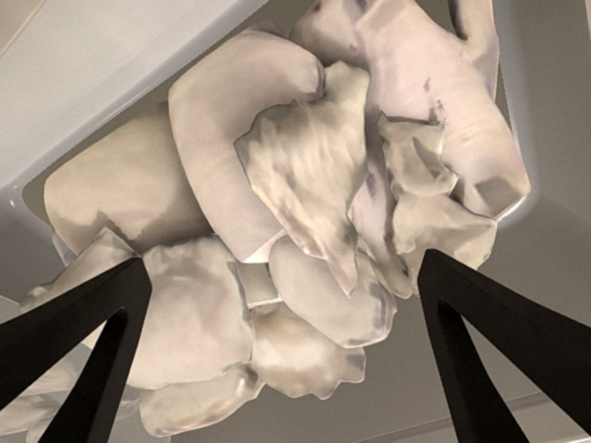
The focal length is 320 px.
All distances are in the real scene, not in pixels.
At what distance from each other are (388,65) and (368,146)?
42mm

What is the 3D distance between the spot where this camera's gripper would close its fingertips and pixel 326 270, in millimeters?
85

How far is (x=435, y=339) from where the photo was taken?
0.089 m

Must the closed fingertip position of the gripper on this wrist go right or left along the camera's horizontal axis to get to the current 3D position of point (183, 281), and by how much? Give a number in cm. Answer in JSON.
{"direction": "left", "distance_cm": 5.1}

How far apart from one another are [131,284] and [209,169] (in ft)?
0.209

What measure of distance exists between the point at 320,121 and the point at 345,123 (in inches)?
0.75

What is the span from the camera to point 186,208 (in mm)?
168

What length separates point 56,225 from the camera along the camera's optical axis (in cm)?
16.4

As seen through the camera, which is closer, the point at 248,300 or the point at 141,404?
the point at 248,300

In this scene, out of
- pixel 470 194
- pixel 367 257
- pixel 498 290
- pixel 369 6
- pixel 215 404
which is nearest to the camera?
pixel 498 290

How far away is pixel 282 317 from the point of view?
0.699 ft

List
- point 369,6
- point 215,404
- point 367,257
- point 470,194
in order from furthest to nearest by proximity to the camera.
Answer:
point 215,404 > point 367,257 > point 470,194 > point 369,6

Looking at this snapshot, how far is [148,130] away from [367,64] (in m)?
0.116

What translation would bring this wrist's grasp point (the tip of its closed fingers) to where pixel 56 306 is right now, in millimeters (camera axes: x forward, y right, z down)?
(-34, -46, 3)

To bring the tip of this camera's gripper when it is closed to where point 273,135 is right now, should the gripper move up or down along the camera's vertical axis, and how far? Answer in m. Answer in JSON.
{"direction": "up", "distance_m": 0.044}

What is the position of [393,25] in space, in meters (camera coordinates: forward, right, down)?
(0.141, 0.043, -0.087)

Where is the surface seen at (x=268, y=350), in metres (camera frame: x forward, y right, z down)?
(0.221, -0.019, 0.089)

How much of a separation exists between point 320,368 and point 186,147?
0.170 metres

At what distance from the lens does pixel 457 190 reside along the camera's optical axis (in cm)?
18.5

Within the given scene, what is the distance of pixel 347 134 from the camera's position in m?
0.156

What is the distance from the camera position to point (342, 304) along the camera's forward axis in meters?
0.190

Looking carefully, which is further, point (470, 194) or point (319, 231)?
point (470, 194)

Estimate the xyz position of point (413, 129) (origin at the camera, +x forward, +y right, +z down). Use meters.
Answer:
(0.156, 0.058, -0.045)

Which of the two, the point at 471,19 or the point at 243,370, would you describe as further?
the point at 243,370

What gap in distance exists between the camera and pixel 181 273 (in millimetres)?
157

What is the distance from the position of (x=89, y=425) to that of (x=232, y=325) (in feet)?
0.330

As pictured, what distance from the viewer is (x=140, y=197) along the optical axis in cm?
15.9
